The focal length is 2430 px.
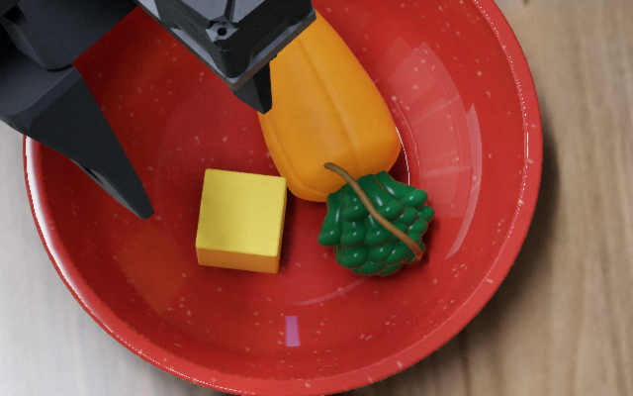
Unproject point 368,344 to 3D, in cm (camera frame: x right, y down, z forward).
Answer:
(1.7, 4.7, 77.9)

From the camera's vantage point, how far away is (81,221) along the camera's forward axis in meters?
0.78

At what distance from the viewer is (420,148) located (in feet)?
2.68

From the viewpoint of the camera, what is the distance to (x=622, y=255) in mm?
816

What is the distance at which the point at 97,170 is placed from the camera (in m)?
0.61

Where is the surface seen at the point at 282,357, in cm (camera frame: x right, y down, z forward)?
(-1.1, 5.1, 78.3)

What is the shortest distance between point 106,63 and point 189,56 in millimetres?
33

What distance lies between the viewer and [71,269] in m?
0.76

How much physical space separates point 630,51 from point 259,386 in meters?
0.19

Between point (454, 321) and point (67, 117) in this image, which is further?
point (454, 321)

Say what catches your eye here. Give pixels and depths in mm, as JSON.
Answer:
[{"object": "orange toy vegetable", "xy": [376, 214], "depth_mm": 767}, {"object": "yellow block", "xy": [243, 205], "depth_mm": 786}]

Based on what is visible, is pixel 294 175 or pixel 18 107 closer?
pixel 18 107

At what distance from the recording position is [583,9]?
32.96 inches

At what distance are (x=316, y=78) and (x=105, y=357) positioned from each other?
0.384 feet

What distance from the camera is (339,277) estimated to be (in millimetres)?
808

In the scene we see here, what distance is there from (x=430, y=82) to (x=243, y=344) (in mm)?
109

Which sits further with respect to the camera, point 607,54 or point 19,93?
point 607,54

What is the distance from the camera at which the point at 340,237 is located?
30.84 inches
